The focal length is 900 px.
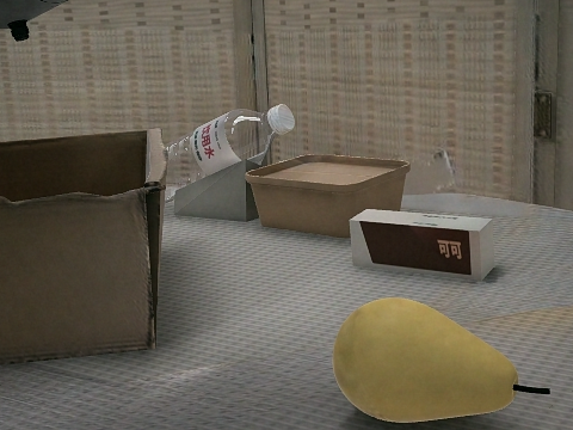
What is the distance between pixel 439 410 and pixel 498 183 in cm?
63.4

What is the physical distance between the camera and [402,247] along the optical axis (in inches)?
28.28

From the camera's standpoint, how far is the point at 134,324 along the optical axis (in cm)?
59.1

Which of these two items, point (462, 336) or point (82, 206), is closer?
point (462, 336)

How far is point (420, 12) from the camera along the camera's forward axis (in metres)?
1.092

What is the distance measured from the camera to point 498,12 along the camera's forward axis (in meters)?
0.997

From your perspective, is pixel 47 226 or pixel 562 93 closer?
pixel 47 226

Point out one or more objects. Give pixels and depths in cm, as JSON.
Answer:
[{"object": "clear plastic bottle", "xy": [188, 158], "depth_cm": 92.3}, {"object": "yellow fruit", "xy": [410, 338], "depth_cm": 44.8}]

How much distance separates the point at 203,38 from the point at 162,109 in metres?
0.129

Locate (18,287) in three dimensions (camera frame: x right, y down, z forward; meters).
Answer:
(-0.171, 0.046, 0.577)

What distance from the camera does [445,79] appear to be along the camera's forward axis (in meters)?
1.079

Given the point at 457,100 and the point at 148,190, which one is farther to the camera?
the point at 457,100

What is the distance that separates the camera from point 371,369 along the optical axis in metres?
0.449

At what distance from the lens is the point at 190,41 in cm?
139.8

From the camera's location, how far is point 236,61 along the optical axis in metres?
1.396

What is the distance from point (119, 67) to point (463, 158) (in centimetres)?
60.6

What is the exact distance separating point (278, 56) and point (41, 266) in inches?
32.51

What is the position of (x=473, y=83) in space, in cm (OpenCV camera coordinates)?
(21.7, -15.3, 104.6)
